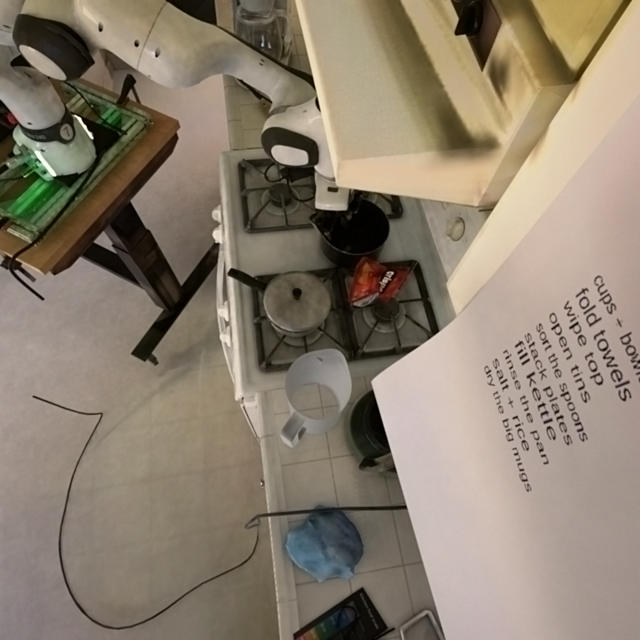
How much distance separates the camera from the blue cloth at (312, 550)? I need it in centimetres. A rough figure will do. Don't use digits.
seventy-seven centimetres

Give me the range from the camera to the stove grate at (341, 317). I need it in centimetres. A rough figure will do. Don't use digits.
one hundred six centimetres

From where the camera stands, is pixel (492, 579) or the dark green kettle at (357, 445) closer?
pixel (492, 579)

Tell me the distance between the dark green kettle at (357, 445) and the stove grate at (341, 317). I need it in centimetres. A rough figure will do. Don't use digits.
thirty-three centimetres

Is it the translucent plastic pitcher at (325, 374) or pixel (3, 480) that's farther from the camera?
pixel (3, 480)

